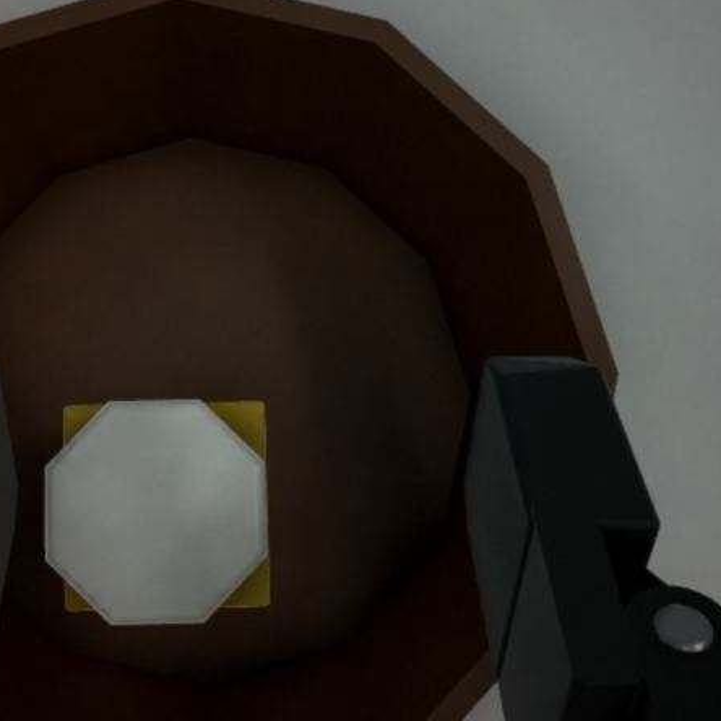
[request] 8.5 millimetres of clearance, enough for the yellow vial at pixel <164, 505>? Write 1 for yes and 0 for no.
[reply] 0
